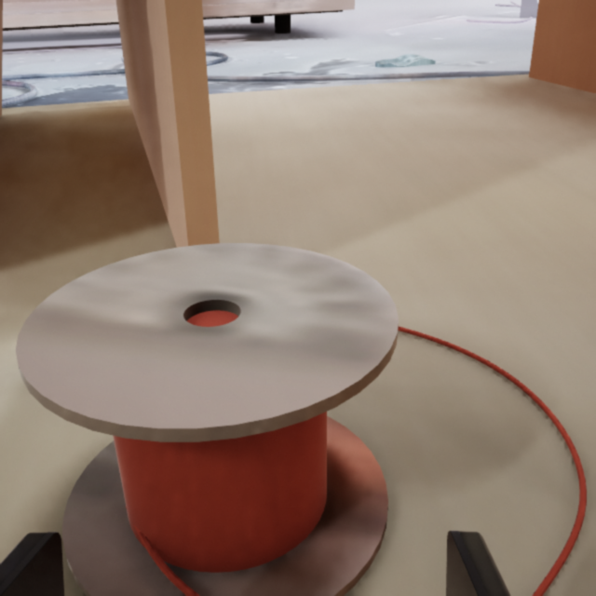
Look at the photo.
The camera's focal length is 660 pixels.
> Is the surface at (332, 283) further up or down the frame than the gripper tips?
Up.
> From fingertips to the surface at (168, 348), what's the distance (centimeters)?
6.0 cm.
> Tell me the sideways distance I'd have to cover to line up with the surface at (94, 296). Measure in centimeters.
Left: 6.0 cm.
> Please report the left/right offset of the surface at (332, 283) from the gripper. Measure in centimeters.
Right: 1.9 cm.
